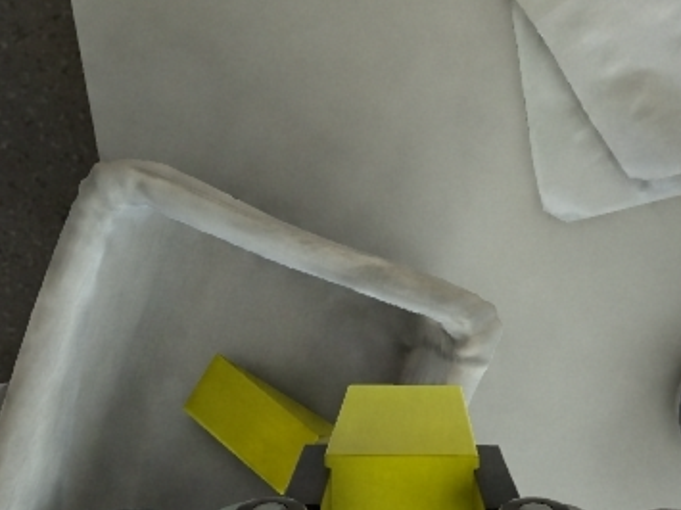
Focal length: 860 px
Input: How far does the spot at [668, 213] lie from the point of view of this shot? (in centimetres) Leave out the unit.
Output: 35.1
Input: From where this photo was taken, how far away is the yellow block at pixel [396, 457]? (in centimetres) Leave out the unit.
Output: 15.9
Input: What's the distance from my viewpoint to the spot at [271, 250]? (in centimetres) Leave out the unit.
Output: 27.8
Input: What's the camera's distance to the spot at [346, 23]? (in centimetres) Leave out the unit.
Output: 35.7
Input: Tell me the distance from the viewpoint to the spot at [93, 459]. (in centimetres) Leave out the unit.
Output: 36.0
